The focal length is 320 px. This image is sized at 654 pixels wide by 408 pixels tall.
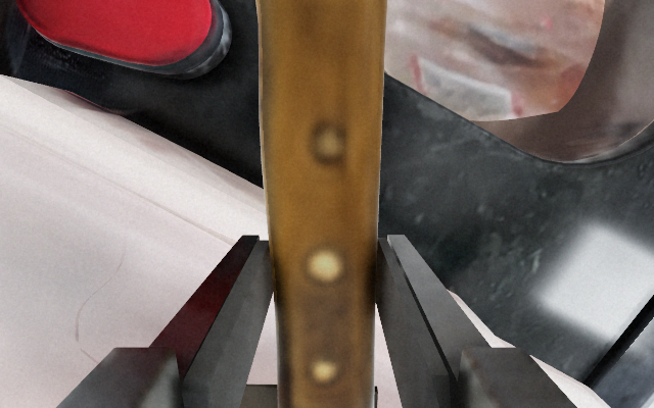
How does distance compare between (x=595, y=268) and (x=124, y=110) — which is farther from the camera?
(x=595, y=268)

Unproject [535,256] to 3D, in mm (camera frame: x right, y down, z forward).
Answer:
(172, 43, 265)

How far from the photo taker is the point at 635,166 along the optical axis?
249mm

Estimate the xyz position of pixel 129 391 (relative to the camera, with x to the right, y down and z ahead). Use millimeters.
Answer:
(-18, 17, 29)

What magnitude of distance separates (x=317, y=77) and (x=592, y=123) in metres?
0.375

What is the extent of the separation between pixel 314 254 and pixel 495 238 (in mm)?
240

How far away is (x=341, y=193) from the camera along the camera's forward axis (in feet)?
0.210

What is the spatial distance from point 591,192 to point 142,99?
1.157ft

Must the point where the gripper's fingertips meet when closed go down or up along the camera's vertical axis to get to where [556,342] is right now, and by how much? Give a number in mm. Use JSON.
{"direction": "down", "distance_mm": 106}

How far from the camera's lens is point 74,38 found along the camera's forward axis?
0.188 meters

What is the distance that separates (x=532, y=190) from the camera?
0.830 ft

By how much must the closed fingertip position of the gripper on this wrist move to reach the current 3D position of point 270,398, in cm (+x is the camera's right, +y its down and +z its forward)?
(-1.4, 3.6, 0.6)

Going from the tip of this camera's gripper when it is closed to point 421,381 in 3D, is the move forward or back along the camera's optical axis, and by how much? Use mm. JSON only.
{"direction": "back", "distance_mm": 38}

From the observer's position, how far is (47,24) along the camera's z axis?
0.185 m

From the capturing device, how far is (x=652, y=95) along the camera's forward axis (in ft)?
0.910

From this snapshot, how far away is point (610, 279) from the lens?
26.9 cm

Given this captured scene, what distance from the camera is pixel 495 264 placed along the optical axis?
0.873 feet

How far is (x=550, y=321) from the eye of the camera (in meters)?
0.277

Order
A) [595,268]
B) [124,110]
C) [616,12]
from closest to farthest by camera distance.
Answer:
1. [124,110]
2. [595,268]
3. [616,12]

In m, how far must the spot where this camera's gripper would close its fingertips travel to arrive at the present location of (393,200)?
0.185

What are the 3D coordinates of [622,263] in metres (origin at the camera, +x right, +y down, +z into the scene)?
(0.245, 0.050, 0.266)

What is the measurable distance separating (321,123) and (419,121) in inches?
7.84

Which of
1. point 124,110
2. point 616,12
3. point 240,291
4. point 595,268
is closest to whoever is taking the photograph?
point 240,291

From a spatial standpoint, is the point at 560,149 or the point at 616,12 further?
the point at 616,12

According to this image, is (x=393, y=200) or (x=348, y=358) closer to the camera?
(x=348, y=358)

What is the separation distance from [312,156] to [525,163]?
244 millimetres
